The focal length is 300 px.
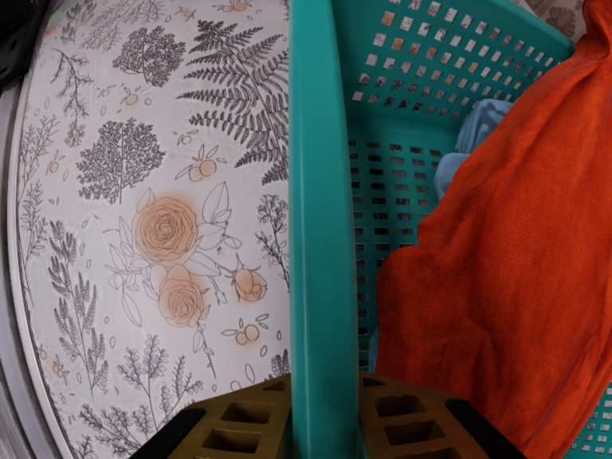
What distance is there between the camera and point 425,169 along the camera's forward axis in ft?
0.61

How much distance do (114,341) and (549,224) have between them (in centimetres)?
22.7

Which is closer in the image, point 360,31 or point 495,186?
point 495,186

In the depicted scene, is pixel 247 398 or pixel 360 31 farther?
pixel 360 31

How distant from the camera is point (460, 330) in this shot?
11.0 centimetres

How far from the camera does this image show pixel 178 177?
0.17 metres

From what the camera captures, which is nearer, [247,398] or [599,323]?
[247,398]

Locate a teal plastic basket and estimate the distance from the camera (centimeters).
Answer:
(317,214), 5.7 centimeters

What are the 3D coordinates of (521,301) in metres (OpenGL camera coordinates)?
(0.093, -0.031, -0.105)

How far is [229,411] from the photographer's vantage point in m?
0.06

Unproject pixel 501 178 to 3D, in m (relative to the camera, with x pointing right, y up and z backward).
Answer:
(0.078, 0.020, -0.102)

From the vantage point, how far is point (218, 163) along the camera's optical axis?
0.17 meters

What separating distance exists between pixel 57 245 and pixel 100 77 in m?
0.13

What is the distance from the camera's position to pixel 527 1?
13.73 inches

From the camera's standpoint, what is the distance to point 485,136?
0.541 feet

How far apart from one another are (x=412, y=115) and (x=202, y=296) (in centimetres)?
17.2

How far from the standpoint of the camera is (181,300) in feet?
0.50

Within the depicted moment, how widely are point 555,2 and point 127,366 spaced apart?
2.448 feet
